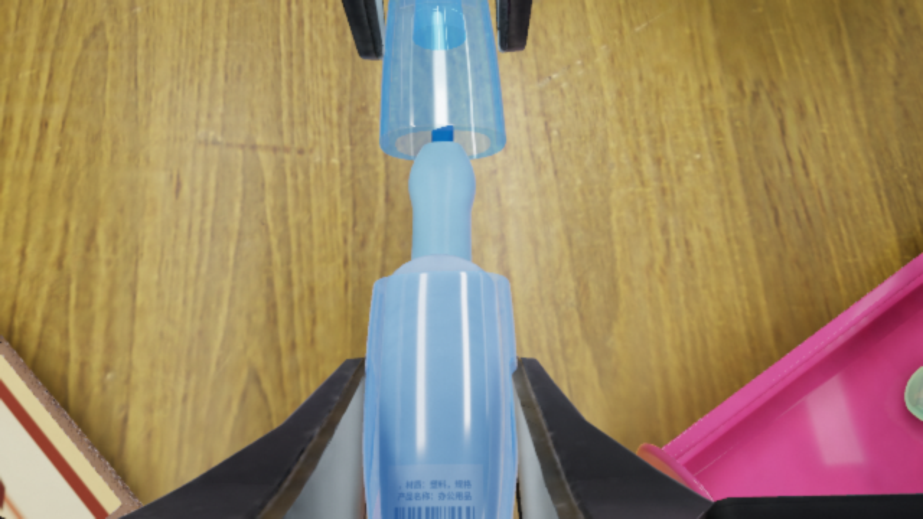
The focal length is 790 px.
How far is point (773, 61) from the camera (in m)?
0.344
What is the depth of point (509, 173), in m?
0.324
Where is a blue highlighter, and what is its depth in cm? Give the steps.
Location: (443, 326)
Opposite edges: (369, 324), (514, 324)
Apparent size = 514 − 369 = 145 px
True size ≈ 2.6 cm
Distance = focal length × true size / apparent size = 790 × 2.6 / 145 = 14.2 cm
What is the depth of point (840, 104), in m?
0.336
